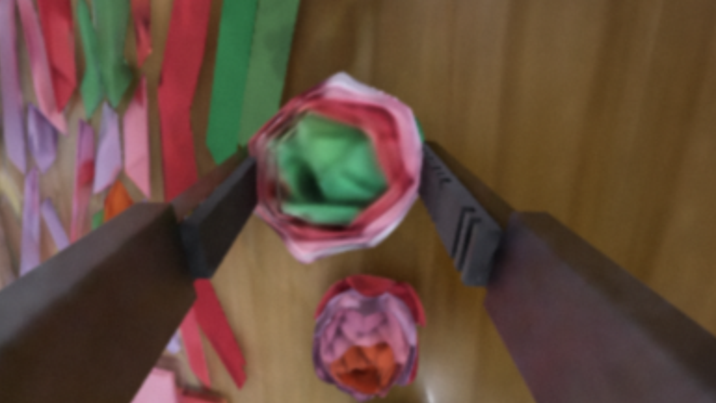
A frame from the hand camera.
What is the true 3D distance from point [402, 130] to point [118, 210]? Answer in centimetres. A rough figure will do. 17
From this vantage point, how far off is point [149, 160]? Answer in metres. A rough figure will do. 0.15
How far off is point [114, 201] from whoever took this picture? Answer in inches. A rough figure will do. 6
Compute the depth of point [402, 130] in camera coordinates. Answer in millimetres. 78
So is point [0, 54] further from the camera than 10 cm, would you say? yes
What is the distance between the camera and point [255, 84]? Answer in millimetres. 131
